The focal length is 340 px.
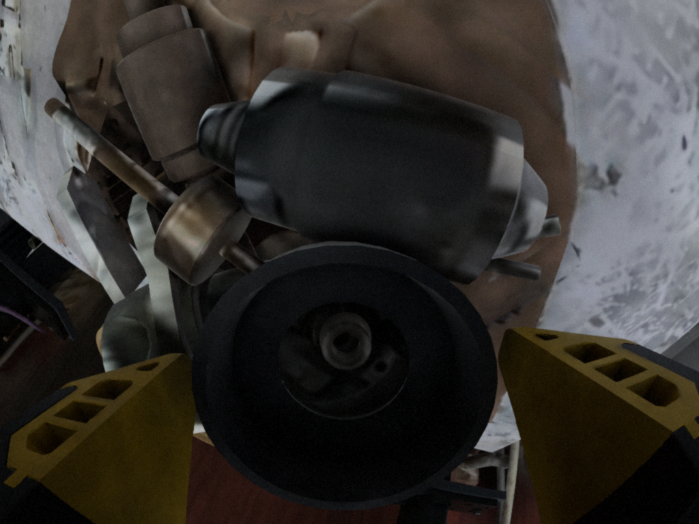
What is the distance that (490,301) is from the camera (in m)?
0.145

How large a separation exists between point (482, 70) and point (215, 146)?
8.5 cm

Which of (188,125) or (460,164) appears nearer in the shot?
(460,164)

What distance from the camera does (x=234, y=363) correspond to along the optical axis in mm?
93

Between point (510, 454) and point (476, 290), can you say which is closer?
point (476, 290)

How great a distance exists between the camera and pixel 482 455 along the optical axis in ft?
2.068

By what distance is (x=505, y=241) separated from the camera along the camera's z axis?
0.080 metres

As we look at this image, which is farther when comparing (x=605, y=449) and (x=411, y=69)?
(x=411, y=69)

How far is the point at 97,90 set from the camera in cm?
11.5

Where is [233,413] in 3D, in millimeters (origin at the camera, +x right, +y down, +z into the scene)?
(-33, 43, 85)

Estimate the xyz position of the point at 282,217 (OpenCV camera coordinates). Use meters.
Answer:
(-0.017, -0.012, 0.086)

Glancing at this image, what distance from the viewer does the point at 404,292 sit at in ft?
0.306

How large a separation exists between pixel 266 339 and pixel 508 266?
0.249ft

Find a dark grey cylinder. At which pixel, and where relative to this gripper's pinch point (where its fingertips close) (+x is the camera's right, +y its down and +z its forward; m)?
(408, 156), offset (0.013, -0.051, -0.025)

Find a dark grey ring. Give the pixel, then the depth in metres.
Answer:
(449, 402), 0.093 metres

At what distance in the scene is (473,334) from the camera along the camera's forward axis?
0.241 ft

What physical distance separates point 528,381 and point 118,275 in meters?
0.158

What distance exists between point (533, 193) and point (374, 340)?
7.7 centimetres

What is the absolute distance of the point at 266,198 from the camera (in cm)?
8.1
